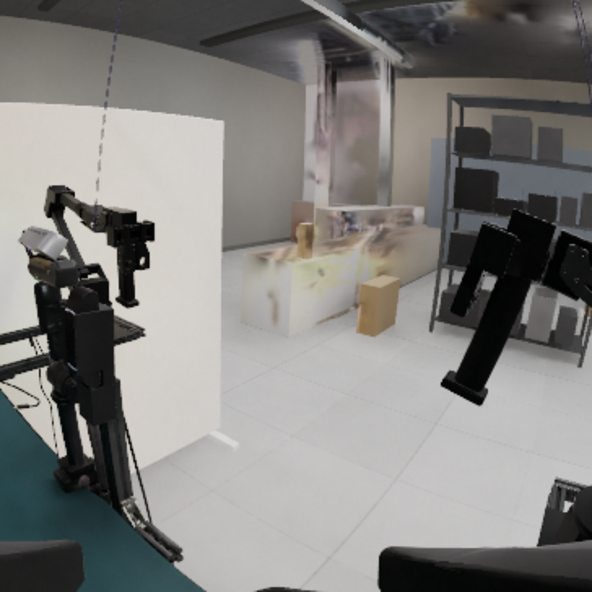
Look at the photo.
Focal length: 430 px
Question: Give the depth of point (x=415, y=591) relative to the camera.
Answer: Approx. 2.7 inches

Question: Along the viewing direction, how far away is point (x=519, y=280)?
Answer: Approx. 12.7 inches

Question: Is it point (x=70, y=542) or point (x=116, y=321) that's farther from the camera?
Answer: Point (x=116, y=321)

Question: Need the farther of point (x=78, y=392) and point (x=150, y=233) from the camera.
Answer: Point (x=150, y=233)

Question: Point (x=80, y=304) is less than 9 inches from camera, true? Reply YES or NO.
Answer: NO

Question: Estimate the distance that separates point (x=78, y=392) and point (x=70, y=542).
Answer: Approx. 12.9 inches

